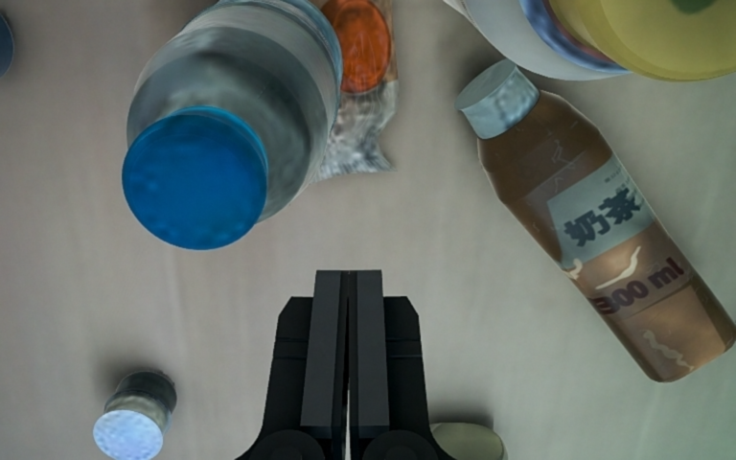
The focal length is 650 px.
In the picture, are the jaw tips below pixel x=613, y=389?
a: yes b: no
b: no
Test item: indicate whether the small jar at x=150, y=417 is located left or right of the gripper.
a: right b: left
b: left
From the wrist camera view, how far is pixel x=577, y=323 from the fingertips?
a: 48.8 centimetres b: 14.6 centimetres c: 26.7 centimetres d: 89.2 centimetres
c: 26.7 centimetres
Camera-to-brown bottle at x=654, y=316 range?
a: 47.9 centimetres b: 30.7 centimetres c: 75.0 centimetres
b: 30.7 centimetres
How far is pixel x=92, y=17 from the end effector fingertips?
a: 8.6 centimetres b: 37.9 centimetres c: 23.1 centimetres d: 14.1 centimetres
c: 23.1 centimetres
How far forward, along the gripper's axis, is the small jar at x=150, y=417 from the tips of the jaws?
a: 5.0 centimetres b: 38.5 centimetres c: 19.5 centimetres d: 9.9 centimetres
d: 9.9 centimetres
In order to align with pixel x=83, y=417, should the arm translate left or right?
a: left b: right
a: left
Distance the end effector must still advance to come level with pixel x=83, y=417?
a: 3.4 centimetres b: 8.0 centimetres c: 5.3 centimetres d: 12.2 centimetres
d: 12.2 centimetres
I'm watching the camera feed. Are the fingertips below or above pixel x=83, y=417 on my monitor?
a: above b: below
a: above
